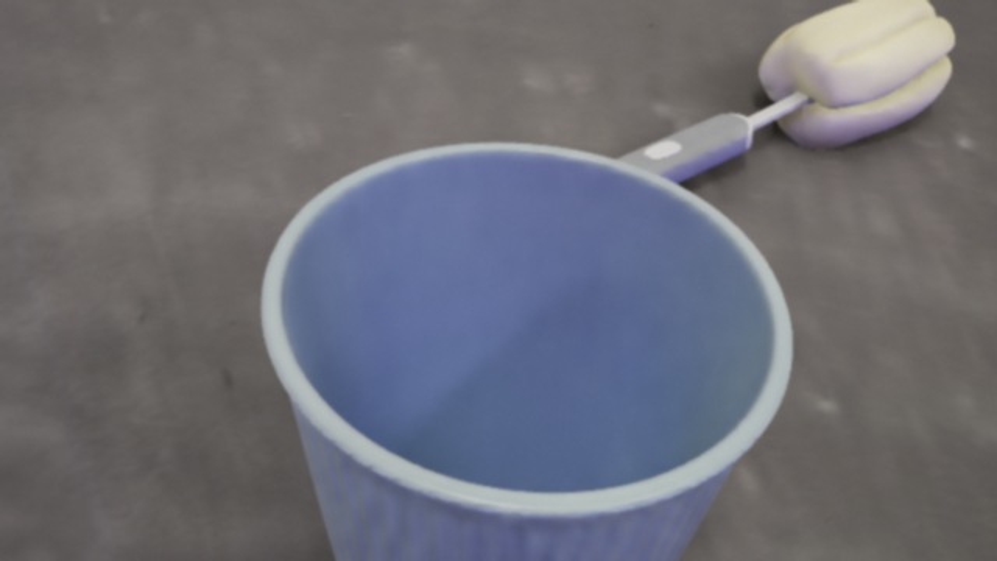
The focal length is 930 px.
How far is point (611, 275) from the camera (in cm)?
18.6
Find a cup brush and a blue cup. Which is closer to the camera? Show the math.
Cup brush: at (834, 81), depth: about 35.7 cm
Blue cup: at (578, 402), depth: about 20.6 cm
Depths: 20.6 < 35.7
Answer: blue cup
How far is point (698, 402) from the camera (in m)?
0.173
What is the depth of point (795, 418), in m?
0.272
